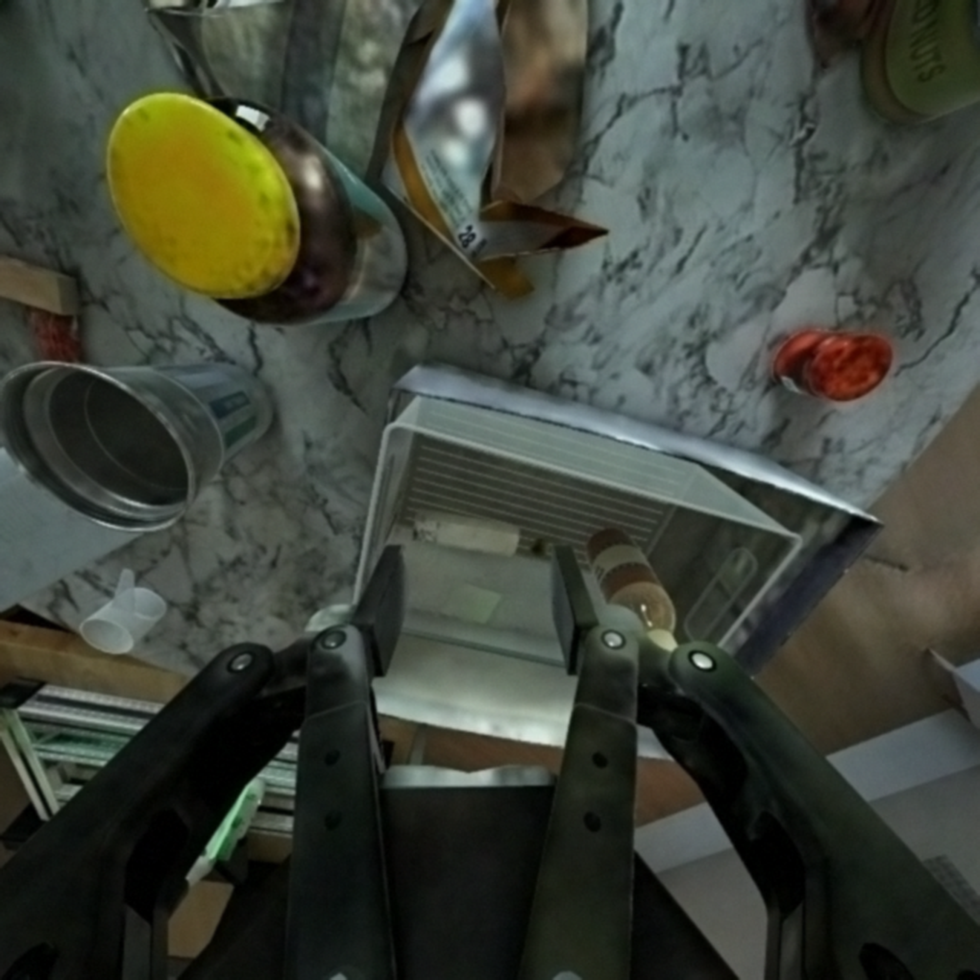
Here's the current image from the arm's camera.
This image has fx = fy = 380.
(1) how far to the snack bag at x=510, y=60 from gripper tips in each direction
Solution: Right by 15 mm / up by 196 mm / forward by 168 mm.
(2) What's the depth to the grey tapered container at x=130, y=467?
Solution: 257 mm.
(3) What planar move lines the claw up with point x=39, y=107, no forward motion?
Solution: Left by 274 mm / up by 190 mm.
(4) Say whether point x=368, y=434 is less than 510 mm from the pincer tips. True or false?
Solution: True.
(5) I need to line up with the grey tapered container at x=130, y=467. How far sideways?
Solution: Left by 237 mm.
(6) Left or right of the gripper: point x=401, y=144?
Solution: Left.
(7) Measure how far point x=401, y=144 sits above or below the gripper's centerline in the wrist view.
Solution: Up by 156 mm.
